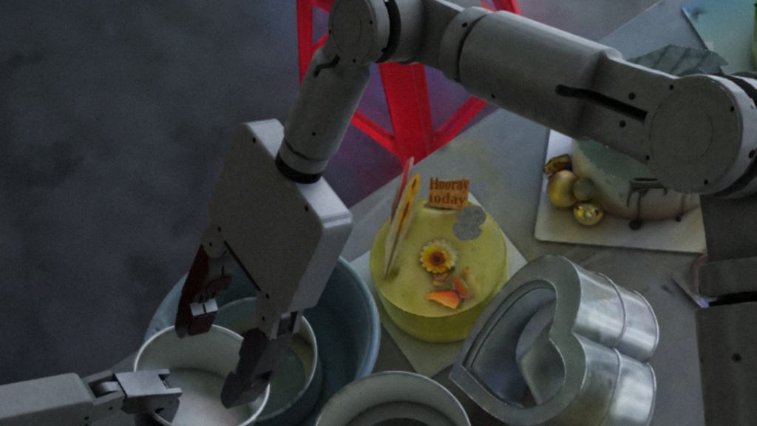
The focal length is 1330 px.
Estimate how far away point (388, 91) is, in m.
2.418
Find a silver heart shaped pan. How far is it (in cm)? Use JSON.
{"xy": [601, 342], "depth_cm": 159.7}
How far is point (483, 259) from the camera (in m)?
1.723
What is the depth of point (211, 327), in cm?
150.9
